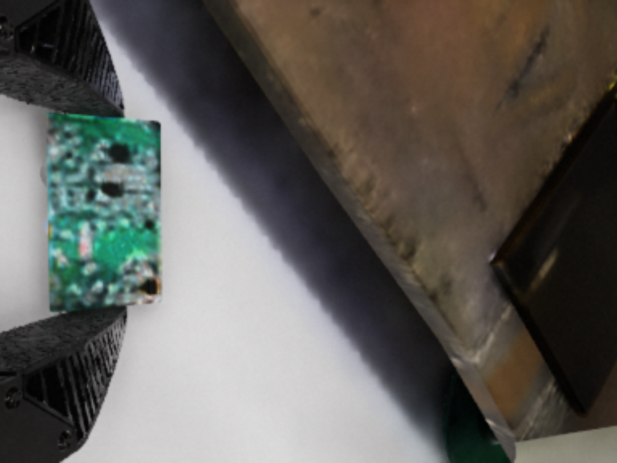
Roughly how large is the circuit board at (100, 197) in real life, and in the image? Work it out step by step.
Actual size ≈ 5.8 cm
Edges: (99, 115), (102, 306)
Size in the image = √((102 − 99)² + (306 − 115)²) = 191 px
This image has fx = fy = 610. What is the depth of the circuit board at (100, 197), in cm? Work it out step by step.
Distance = focal length × actual size ÷ size in the image = 610 × 5.8 ÷ 191 = 18.5 cm
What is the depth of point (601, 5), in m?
0.227
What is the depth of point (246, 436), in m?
0.239
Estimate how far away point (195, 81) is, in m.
0.221
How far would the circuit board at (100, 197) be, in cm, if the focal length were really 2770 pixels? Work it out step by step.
Distance = focal length × actual size ÷ size in the image = 2770 × 5.8 ÷ 191 = 84.1 cm
